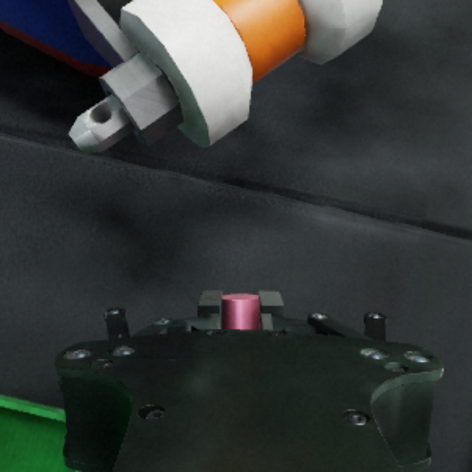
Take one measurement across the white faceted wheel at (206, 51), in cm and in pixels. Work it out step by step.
Real size ≈ 2.5 cm
Opposite edges: (166, 75), (238, 33)
Apparent size = √((238 − 166)² + (75 − 33)²) = 83 px
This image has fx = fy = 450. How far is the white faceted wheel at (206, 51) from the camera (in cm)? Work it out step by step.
Distance from the camera = focal length × real size / apparent size = 450 × 2.5 / 83 = 13.6 cm
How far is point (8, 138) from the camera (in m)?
0.262
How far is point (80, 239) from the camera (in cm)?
24.4
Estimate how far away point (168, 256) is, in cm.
23.9
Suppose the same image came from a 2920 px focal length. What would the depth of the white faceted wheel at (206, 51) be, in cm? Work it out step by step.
Distance from the camera = focal length × real size / apparent size = 2920 × 2.5 / 83 = 88.0 cm
